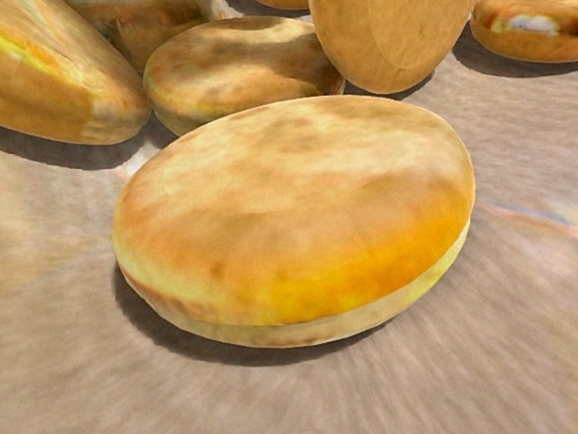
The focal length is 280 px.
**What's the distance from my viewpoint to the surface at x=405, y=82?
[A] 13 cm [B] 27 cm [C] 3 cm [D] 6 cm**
[A]

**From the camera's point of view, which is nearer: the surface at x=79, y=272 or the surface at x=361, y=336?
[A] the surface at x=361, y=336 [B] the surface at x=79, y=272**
[A]

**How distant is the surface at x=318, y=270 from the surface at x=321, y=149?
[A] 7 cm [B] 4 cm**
[B]

